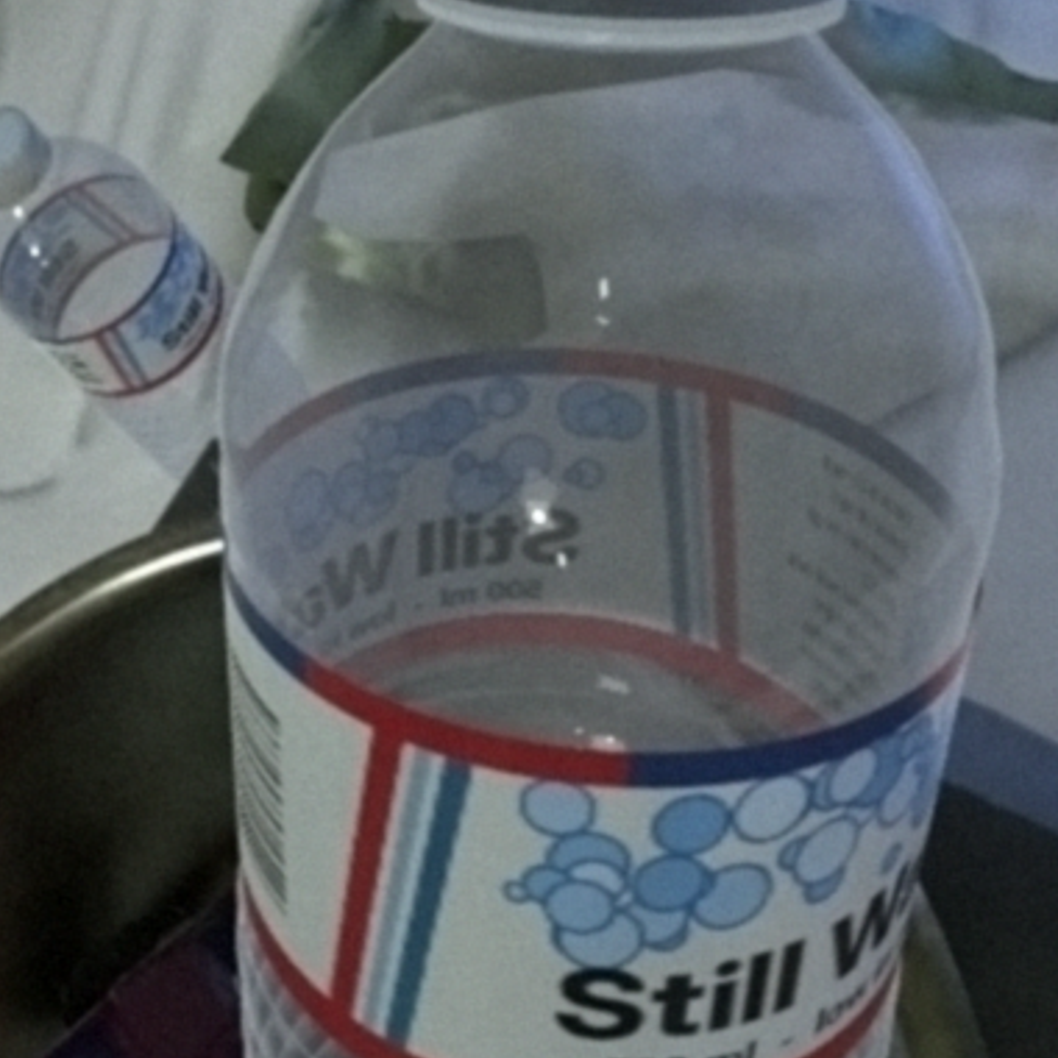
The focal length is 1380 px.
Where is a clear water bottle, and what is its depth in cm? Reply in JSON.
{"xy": [561, 705], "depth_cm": 9.1}
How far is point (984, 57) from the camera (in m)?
0.49
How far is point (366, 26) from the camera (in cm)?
53.9
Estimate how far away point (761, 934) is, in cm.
10.0
